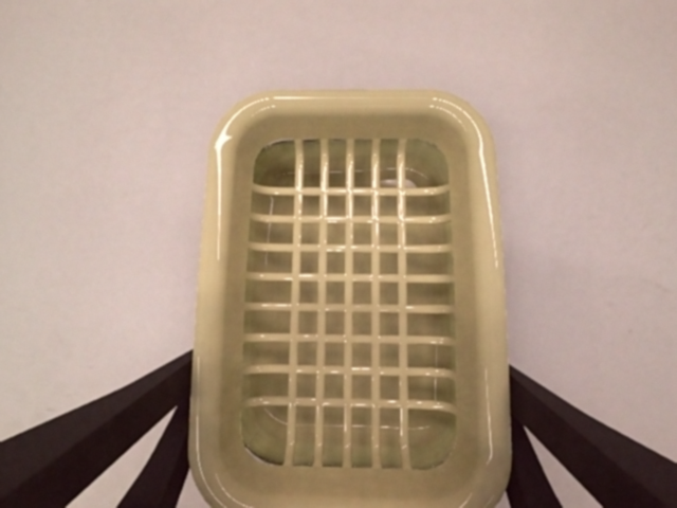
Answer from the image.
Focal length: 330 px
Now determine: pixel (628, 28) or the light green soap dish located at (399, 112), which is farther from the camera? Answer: Pixel (628, 28), by depth.
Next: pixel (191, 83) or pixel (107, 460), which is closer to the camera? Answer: Pixel (107, 460) is nearer the lens.
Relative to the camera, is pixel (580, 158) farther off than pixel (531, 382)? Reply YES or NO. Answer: YES
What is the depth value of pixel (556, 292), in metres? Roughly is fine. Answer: 0.13 meters or so.
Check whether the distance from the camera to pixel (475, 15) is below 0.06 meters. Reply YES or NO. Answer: NO
